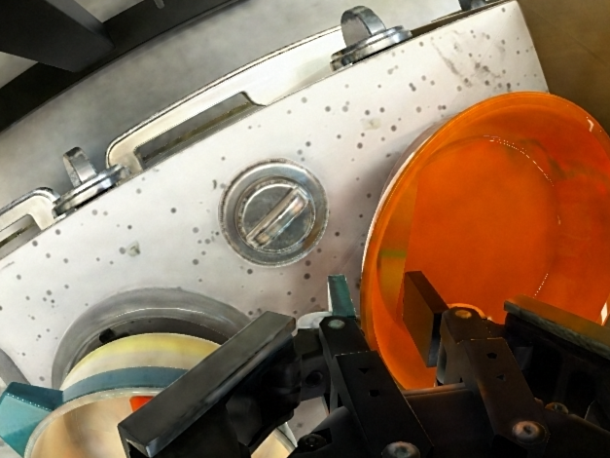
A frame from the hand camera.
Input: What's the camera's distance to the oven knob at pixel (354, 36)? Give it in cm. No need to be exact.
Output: 25 cm.
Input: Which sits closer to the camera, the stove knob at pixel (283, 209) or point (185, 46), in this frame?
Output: The stove knob at pixel (283, 209) is nearer.
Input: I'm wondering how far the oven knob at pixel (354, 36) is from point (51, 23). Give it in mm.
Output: ~335 mm
